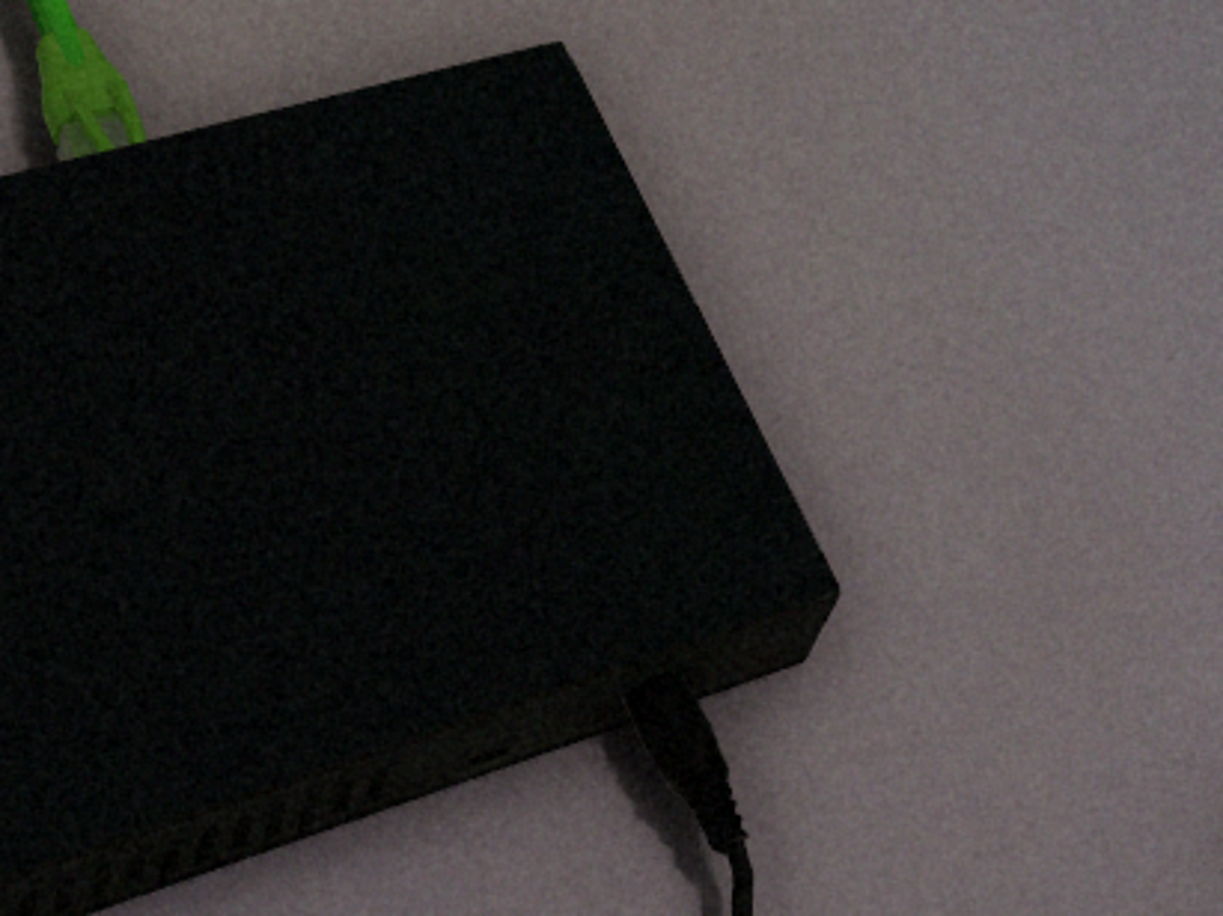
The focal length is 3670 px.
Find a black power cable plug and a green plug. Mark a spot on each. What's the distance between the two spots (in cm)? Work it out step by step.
Black power cable plug: at (679, 762), depth ≈ 52.0 cm
Green plug: at (96, 111), depth ≈ 53.9 cm
Offset in the image plane ≈ 12.8 cm
Depth offset = 53.9 − 52.0 = 1.9 cm
Straight-line distance = √(offset in the image plane² + depth offset²) = √(12.8² + 1.9²) = 12.9 cm
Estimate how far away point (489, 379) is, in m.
0.533
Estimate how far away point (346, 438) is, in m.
0.520
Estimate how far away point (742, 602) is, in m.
0.528
